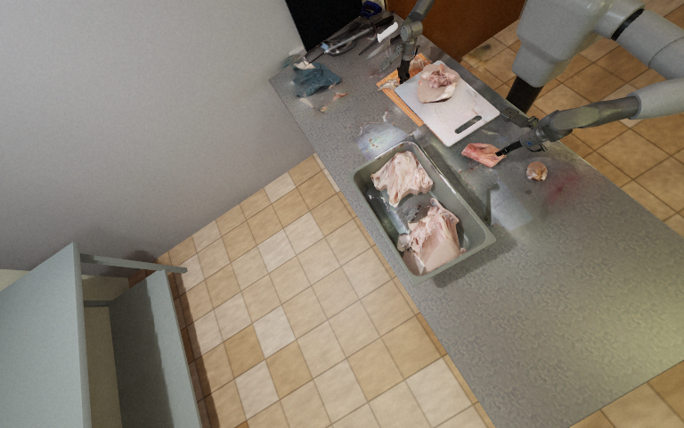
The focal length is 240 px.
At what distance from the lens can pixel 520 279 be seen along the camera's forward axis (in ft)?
2.979

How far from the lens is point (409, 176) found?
1.043 m

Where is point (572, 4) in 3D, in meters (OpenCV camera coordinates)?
(0.751, -0.684, 0.795)

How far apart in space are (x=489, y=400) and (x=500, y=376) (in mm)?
86

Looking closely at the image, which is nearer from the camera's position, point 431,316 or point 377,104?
point 431,316

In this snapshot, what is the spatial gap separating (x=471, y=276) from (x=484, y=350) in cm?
25.6

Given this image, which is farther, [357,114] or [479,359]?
[357,114]

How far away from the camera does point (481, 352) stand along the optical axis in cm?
86.8

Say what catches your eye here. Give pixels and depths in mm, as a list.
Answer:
- crumpled teal cloth [325, 79]: 1437 mm
- large deep tray [483, 238]: 853 mm
- pale meat slab [429, 95]: 1224 mm
- white cutting board [439, 117]: 1193 mm
- reddish meat slab [482, 152]: 1072 mm

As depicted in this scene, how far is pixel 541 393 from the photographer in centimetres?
79.5

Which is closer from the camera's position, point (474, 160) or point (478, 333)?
point (478, 333)

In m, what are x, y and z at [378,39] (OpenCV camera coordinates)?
(0.215, -1.038, 1.453)

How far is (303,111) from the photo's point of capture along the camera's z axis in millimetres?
1442

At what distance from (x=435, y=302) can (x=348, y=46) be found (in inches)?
59.38

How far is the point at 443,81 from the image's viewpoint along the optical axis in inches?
47.35

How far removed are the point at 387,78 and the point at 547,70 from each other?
708mm

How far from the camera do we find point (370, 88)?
53.88 inches

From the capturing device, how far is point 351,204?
1.175 meters
